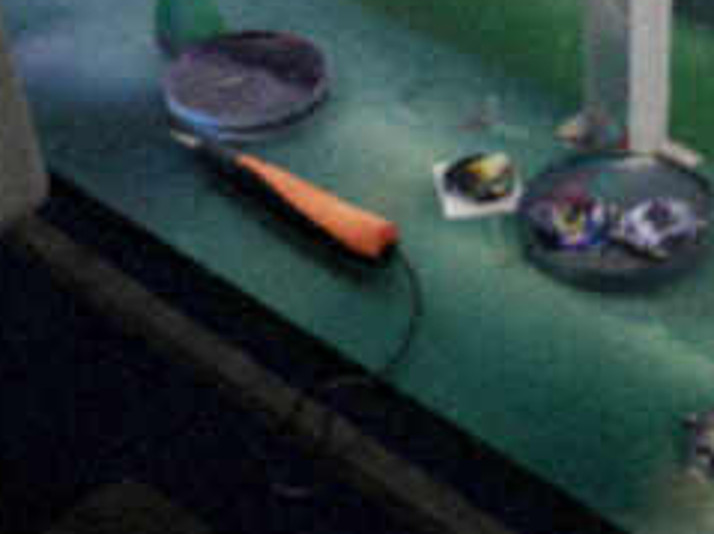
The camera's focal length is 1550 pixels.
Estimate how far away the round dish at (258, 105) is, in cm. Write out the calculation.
True size ≈ 13.6 cm
Opposite edges: (164, 85), (330, 85)
Apparent size = 330 − 164 = 166 px
Distance = focal length × true size / apparent size = 1550 × 13.6 / 166 = 127.0 cm
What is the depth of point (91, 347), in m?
2.159
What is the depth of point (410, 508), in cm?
165.4
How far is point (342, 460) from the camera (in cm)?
171.2
